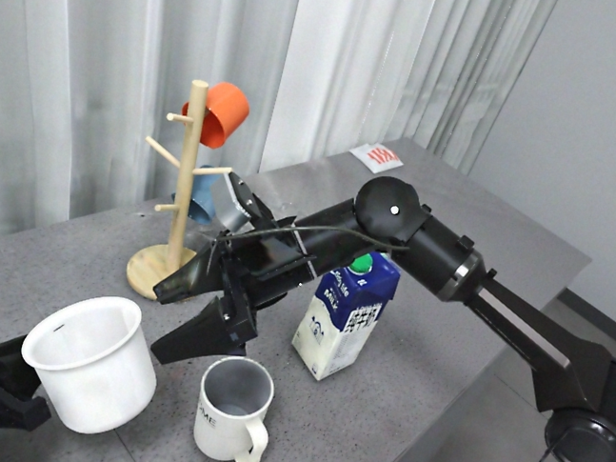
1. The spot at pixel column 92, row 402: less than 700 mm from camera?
yes
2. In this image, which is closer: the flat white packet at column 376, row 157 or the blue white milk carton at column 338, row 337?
The blue white milk carton is closest.
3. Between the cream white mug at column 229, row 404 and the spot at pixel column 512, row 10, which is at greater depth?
The spot at pixel column 512, row 10 is farther.
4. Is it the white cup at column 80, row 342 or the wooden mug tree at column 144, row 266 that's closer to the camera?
That would be the white cup.
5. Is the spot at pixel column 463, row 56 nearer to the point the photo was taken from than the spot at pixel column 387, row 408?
no
